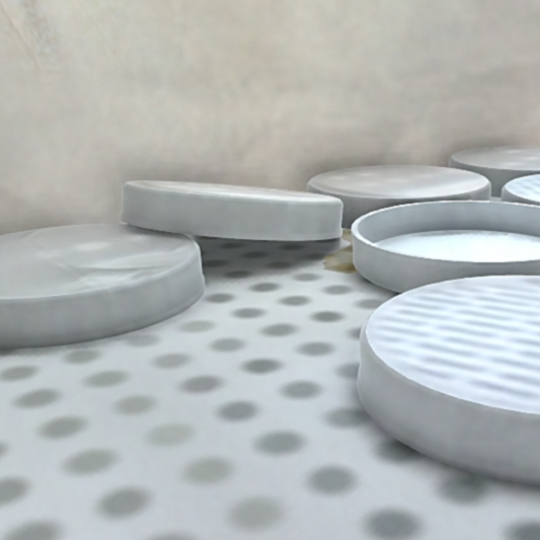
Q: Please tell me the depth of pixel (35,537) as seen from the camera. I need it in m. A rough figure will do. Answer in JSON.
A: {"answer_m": 0.13}
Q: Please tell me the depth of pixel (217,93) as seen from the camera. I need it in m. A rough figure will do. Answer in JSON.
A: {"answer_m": 0.34}
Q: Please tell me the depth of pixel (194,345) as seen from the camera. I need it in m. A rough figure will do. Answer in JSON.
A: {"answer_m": 0.20}
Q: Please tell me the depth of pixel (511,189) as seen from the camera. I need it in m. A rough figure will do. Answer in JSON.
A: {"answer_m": 0.32}
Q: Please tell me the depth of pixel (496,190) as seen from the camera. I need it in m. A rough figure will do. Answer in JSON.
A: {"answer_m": 0.37}
